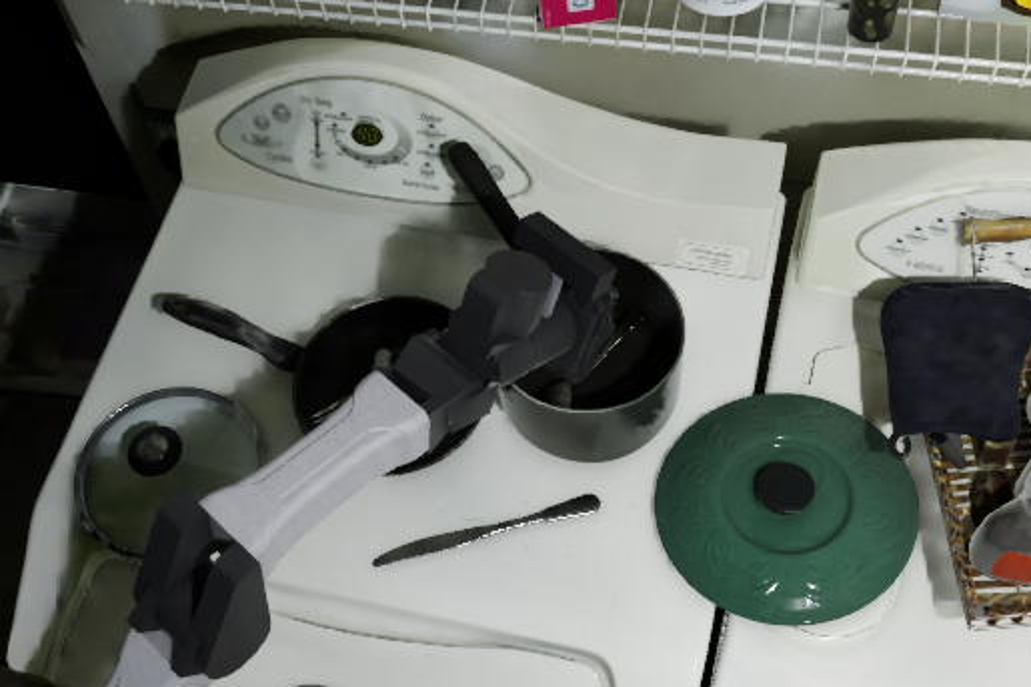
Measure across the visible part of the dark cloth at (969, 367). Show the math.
Actual size ≈ 12.7 cm
Endpoints: (887, 372), (1022, 364)
Size in the image = √((1022 − 887)² + (372 − 364)²) = 135 px
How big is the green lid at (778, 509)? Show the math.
Actual size ≈ 24.5 cm
Endpoints: (655, 509), (918, 509)
Size in the image = 918 − 655 = 263 px
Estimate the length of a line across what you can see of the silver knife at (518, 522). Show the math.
Actual size ≈ 22.8 cm
Endpoints: (372, 562), (600, 500)
Size in the image = √((600 − 372)² + (562 − 500)²) = 236 px
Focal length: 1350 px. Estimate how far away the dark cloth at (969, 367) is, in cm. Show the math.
Depth = focal length × actual size ÷ size in the image = 1350 × 12.7 ÷ 135 = 127.0 cm
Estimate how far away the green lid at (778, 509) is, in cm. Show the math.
Depth = focal length × actual size ÷ size in the image = 1350 × 24.5 ÷ 263 = 125.8 cm
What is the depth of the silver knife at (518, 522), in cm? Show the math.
Depth = focal length × actual size ÷ size in the image = 1350 × 22.8 ÷ 236 = 130.4 cm
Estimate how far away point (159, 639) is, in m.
1.04
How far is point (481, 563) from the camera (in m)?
1.30
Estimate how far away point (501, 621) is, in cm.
127.2
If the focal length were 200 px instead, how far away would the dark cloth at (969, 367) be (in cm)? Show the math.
Depth = focal length × actual size ÷ size in the image = 200 × 12.7 ÷ 135 = 18.8 cm
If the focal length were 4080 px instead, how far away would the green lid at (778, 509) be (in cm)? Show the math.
Depth = focal length × actual size ÷ size in the image = 4080 × 24.5 ÷ 263 = 380.1 cm
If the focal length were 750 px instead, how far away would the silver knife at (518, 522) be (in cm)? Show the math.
Depth = focal length × actual size ÷ size in the image = 750 × 22.8 ÷ 236 = 72.5 cm
